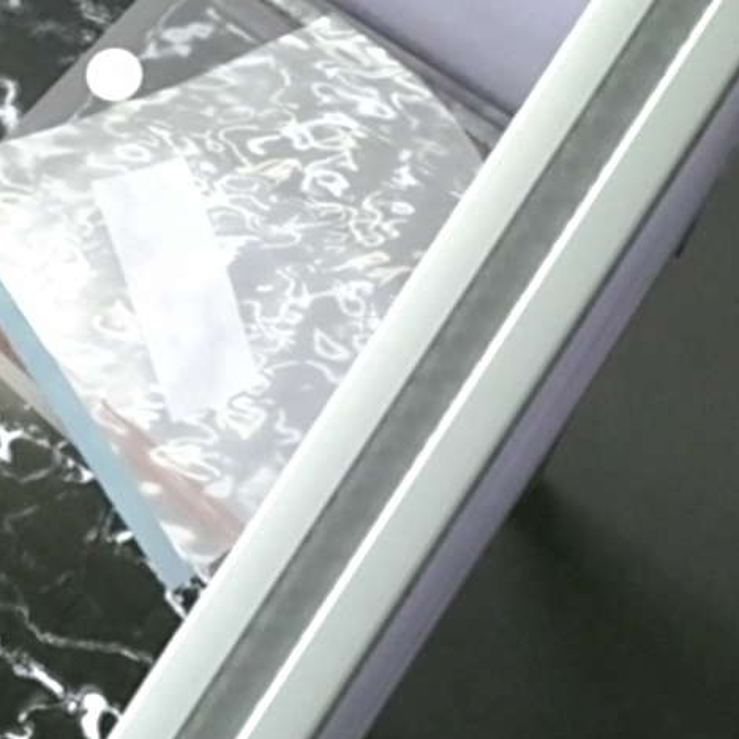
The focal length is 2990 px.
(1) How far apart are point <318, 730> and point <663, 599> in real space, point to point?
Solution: approximately 1.76 m
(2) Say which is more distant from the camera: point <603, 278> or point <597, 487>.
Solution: point <597, 487>
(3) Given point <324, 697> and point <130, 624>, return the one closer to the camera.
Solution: point <324, 697>
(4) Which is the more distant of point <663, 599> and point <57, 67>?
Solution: point <663, 599>
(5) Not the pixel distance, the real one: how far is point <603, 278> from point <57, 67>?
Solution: approximately 1.03 m
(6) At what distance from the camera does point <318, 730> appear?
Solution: approximately 0.52 m
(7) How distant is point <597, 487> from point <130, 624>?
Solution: approximately 0.86 m
